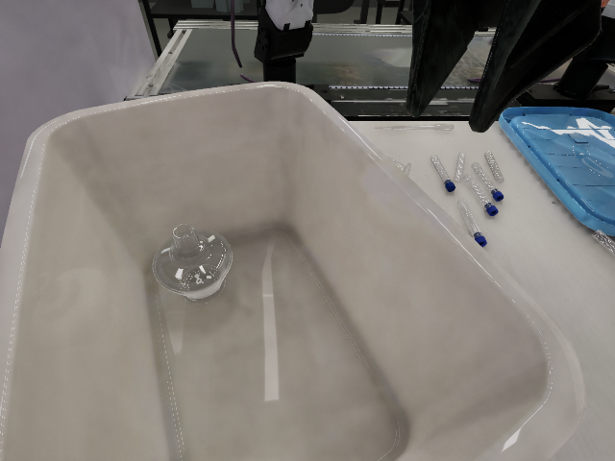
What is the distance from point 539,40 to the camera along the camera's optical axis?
171 millimetres

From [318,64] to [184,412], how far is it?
78.3 centimetres

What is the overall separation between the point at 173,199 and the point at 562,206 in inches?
21.20

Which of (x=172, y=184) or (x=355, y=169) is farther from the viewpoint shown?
(x=172, y=184)

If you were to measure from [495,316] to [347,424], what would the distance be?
0.174 m

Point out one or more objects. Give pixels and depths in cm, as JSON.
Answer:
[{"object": "clear tube", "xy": [461, 201], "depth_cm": 46.5}, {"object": "clear glass vessel", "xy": [195, 254], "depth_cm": 30.4}]

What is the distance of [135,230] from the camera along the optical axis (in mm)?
339

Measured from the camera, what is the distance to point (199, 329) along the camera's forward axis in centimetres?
32.7

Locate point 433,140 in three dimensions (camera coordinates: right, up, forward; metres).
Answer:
(0.231, 0.165, 0.593)

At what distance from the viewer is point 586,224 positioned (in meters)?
0.448

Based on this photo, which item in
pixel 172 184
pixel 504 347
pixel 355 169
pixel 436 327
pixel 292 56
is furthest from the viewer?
pixel 292 56

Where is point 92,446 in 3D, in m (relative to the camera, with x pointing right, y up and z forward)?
(-0.104, -0.105, 0.158)

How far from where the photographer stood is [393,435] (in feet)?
0.890

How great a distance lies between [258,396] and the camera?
11.30 inches

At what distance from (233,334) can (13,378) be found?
0.681 ft

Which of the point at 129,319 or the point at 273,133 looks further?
the point at 273,133

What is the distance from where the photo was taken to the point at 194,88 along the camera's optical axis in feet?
2.255

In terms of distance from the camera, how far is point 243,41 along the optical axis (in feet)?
2.932
